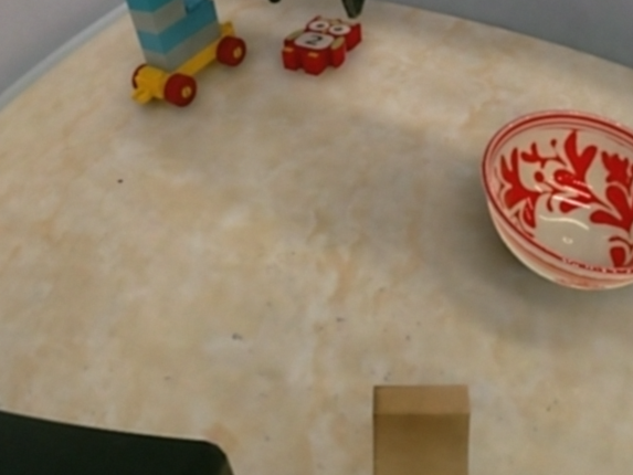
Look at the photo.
the surface at x=334, y=454 range from camera (millimeters)	221
farther target (the surface at x=452, y=206, the surface at x=133, y=164)	surface at x=133, y=164
the surface at x=447, y=178 distance from viewpoint (millimeters)	319
